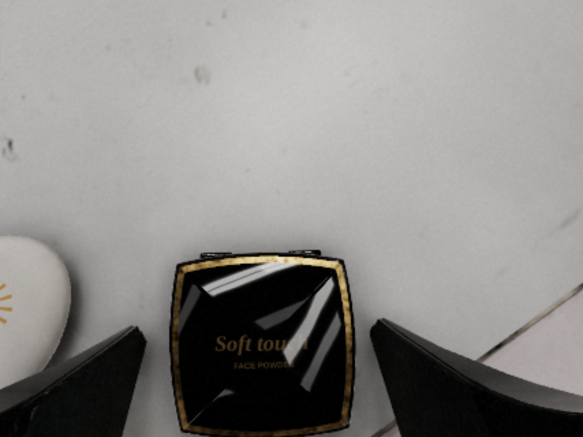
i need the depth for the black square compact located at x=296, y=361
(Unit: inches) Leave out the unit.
5.2
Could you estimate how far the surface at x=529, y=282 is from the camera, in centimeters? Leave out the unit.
15.9
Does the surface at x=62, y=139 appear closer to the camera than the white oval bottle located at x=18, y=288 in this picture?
No
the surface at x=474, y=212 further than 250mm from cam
No
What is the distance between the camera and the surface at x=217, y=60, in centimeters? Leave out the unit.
16.3
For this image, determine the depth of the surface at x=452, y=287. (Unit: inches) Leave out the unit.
6.2
